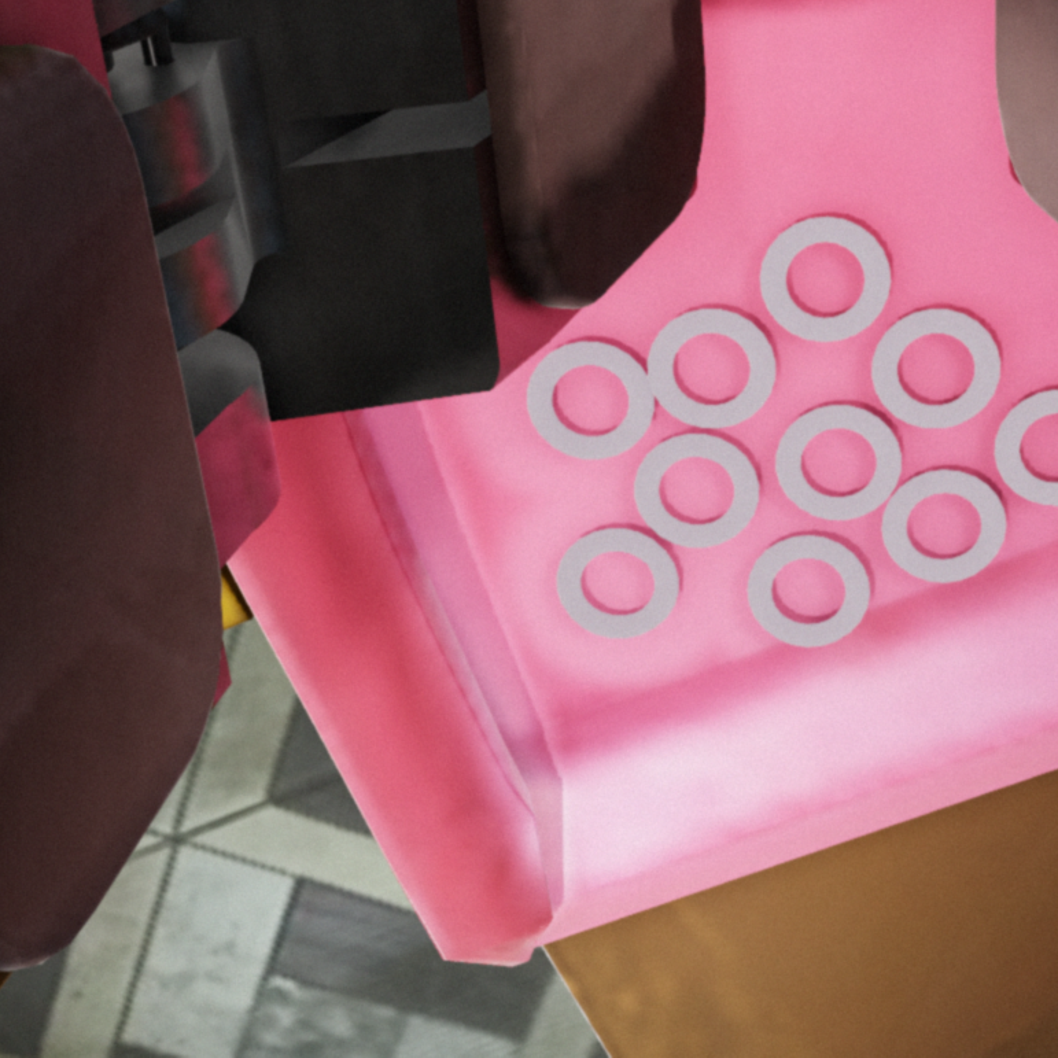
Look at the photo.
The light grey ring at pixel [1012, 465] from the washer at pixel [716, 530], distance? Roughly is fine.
3 cm.
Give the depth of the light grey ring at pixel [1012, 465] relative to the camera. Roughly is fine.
19 cm.
